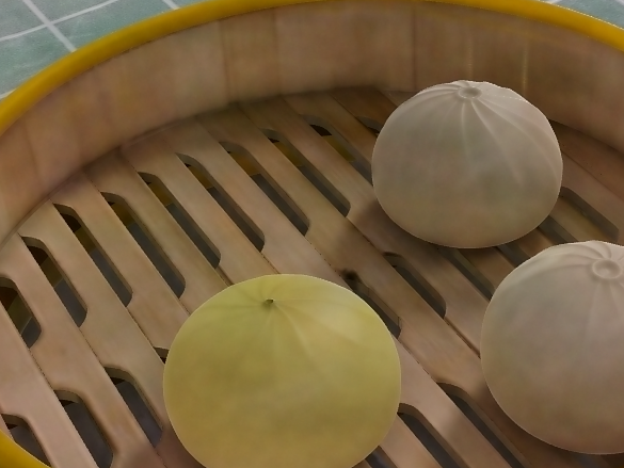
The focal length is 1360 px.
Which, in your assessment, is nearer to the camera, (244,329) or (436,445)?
(244,329)

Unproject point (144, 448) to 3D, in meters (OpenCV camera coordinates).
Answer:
(-0.040, 0.052, 0.328)

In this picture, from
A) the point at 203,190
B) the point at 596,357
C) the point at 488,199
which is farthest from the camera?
the point at 203,190

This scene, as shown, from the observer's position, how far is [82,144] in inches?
16.08

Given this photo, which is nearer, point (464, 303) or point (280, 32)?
point (464, 303)

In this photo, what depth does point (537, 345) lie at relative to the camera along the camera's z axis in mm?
300

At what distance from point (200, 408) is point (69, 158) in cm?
13.4

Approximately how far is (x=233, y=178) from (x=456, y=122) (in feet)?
0.264

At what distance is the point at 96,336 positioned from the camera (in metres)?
0.358

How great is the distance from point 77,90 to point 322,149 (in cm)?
7.6

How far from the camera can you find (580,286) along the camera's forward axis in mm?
301

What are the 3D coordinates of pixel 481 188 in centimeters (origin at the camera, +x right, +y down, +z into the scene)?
(4.4, -1.2, 35.3)

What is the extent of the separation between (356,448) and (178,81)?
163 millimetres

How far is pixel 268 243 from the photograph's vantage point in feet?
1.258

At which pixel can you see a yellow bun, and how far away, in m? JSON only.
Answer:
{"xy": [298, 343], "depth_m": 0.296}

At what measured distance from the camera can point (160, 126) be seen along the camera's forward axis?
1.403 ft

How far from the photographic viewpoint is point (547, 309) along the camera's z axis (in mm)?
301

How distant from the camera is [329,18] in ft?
1.386
